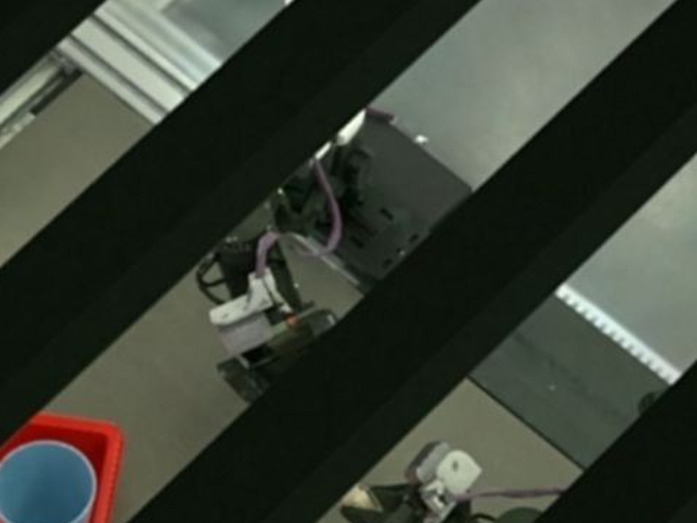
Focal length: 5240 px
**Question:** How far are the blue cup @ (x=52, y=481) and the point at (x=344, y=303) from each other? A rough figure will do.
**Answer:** Approx. 0.3 m.

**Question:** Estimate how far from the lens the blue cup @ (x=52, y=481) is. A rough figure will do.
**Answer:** Approx. 4.5 m.

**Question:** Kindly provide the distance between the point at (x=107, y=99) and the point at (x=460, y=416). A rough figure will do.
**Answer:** Approx. 0.5 m.

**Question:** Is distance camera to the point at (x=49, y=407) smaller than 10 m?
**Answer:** Yes.

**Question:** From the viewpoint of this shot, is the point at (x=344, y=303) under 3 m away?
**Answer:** No.

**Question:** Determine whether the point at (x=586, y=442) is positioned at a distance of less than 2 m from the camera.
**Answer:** No.

